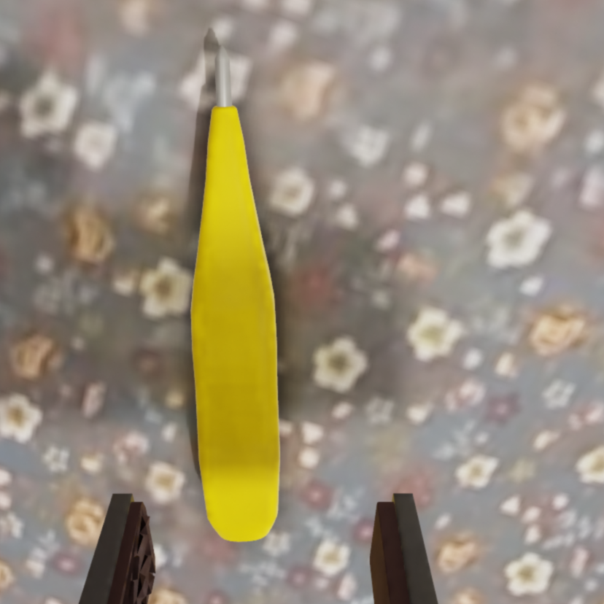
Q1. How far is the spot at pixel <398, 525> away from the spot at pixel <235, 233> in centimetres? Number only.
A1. 6.1

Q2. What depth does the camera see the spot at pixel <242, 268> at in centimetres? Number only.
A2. 12.7

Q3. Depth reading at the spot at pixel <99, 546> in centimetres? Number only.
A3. 10.7

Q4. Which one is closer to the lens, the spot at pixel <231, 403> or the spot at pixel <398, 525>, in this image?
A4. spot at pixel <398, 525>

